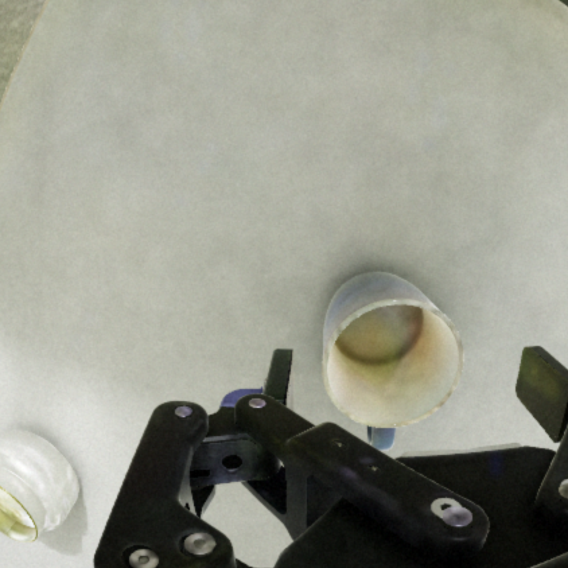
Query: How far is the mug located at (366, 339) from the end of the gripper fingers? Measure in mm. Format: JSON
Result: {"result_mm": 73}
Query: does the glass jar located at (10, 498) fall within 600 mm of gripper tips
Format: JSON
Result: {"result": true}
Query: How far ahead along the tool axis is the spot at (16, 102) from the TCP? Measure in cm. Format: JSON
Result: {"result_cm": 7.5}
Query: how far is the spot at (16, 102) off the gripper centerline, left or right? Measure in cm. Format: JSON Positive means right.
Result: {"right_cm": -22.6}
